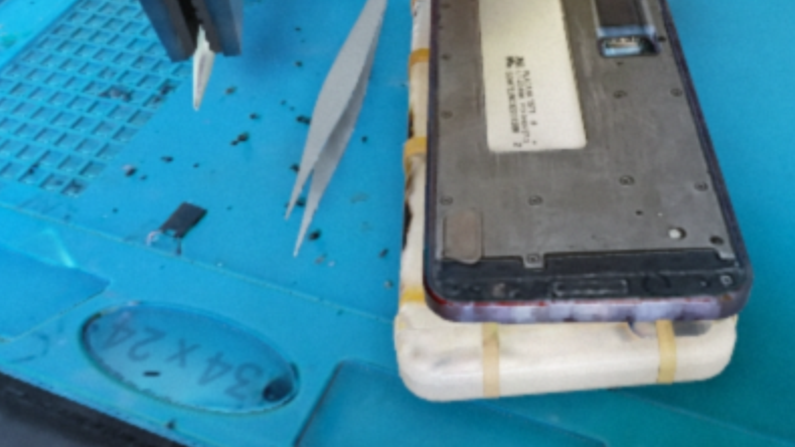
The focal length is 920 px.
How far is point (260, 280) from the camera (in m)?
0.232
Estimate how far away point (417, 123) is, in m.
0.252
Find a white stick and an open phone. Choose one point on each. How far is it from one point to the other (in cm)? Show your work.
White stick: at (202, 55), depth ≈ 23.7 cm
Open phone: at (552, 228), depth ≈ 20.9 cm
Gap in the image plane ≈ 9.5 cm
Depth gap = 23.7 - 20.9 = 2.8 cm
Total distance = √(gap in the image plane² + depth gap²) = √(9.5² + 2.8²) = 9.9 cm
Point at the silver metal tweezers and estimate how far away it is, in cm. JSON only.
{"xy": [355, 65], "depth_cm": 27.8}
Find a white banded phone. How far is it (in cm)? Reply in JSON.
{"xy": [512, 369], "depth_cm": 19.1}
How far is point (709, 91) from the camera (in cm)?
26.6
